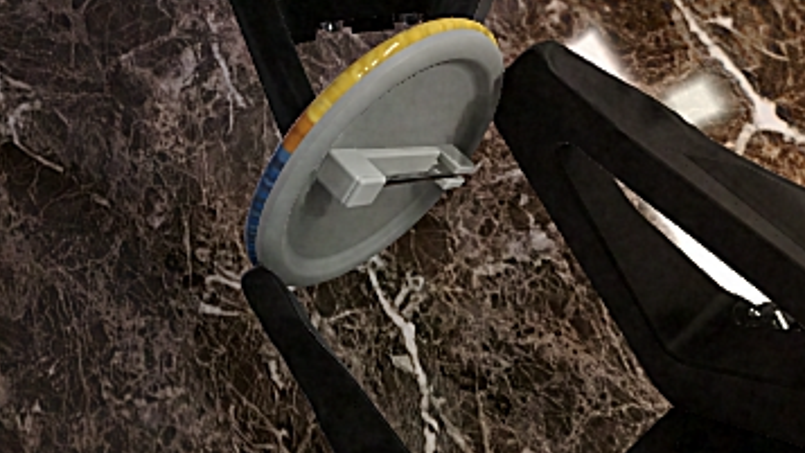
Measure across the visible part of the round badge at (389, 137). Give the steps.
True span ≈ 4.0 cm
Edge pixels: (250, 258), (497, 45)
Apparent span = sqrt((497 - 250)^2 + (258 - 45)^2) = 326 px
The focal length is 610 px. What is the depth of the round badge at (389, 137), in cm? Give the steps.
Depth = focal length * true span / apparent span = 610 * 4.0 / 326 = 7.5 cm
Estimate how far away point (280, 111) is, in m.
0.129
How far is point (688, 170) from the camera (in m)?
0.070
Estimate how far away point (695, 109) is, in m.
0.322
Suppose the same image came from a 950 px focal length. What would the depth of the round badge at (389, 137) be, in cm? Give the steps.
Depth = focal length * true span / apparent span = 950 * 4.0 / 326 = 11.7 cm
